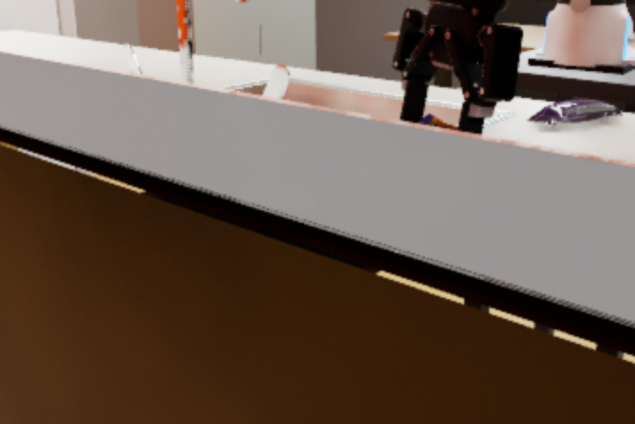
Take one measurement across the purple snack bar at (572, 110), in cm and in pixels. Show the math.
Real size ≈ 11.4 cm
Opposite edges: (531, 116), (613, 106)
Apparent size = √((613 − 531)² + (116 − 106)²) = 83 px
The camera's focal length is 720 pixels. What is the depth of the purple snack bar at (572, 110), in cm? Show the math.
Distance = focal length × real size ÷ apparent size = 720 × 11.4 ÷ 83 = 98.9 cm
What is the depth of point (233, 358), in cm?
75.2
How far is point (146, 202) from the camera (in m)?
0.789
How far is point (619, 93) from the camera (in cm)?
116.0
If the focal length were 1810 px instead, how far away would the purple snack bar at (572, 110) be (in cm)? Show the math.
Distance = focal length × real size ÷ apparent size = 1810 × 11.4 ÷ 83 = 248.6 cm
